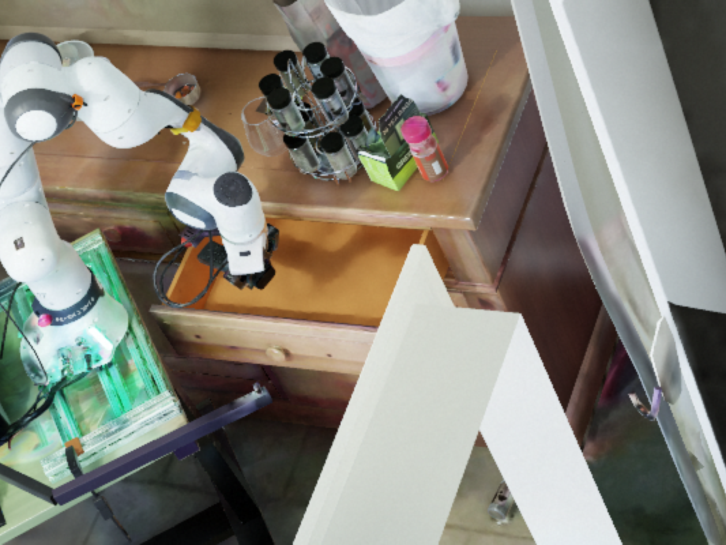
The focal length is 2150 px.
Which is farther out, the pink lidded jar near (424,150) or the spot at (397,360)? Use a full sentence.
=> Of the pink lidded jar near (424,150) and the spot at (397,360), the more distant from the viewpoint is the pink lidded jar near (424,150).
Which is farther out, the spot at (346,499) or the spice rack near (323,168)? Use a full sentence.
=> Of the spot at (346,499) and the spice rack near (323,168), the more distant from the viewpoint is the spice rack near (323,168).
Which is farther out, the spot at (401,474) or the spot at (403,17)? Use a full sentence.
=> Of the spot at (401,474) and the spot at (403,17), the more distant from the viewpoint is the spot at (403,17).
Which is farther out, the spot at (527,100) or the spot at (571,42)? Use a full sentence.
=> Of the spot at (527,100) and the spot at (571,42), the more distant from the viewpoint is the spot at (527,100).
